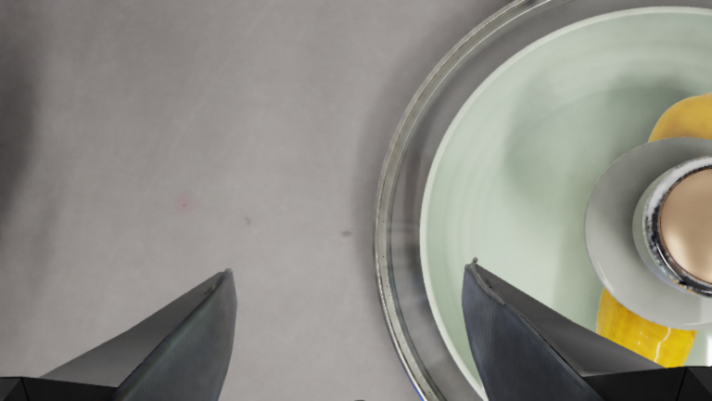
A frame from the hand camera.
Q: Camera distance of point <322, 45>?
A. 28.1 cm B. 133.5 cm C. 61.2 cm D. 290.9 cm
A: A
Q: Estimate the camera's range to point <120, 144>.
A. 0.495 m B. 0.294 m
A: B
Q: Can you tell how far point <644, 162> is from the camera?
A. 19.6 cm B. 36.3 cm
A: A
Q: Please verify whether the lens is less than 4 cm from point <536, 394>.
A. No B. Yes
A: A
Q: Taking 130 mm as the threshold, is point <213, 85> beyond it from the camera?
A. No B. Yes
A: B
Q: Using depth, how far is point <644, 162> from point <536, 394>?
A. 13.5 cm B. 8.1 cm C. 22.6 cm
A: A
